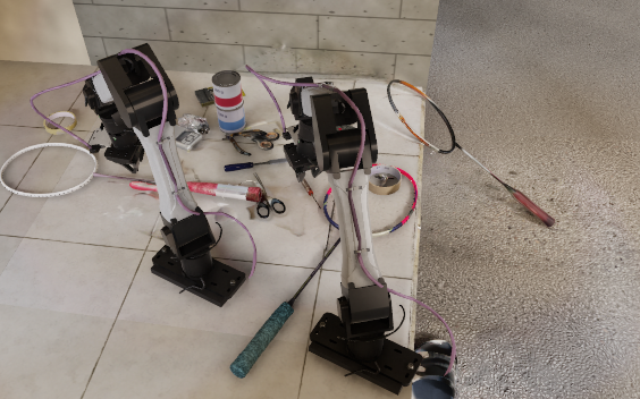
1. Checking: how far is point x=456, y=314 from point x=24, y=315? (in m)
1.05 m
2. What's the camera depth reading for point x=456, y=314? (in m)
1.65 m
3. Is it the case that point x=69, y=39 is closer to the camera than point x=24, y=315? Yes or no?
no
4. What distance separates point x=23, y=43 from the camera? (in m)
1.89 m
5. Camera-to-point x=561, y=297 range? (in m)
1.70 m
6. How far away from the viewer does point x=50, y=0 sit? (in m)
1.78 m
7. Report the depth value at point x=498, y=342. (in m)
1.58 m
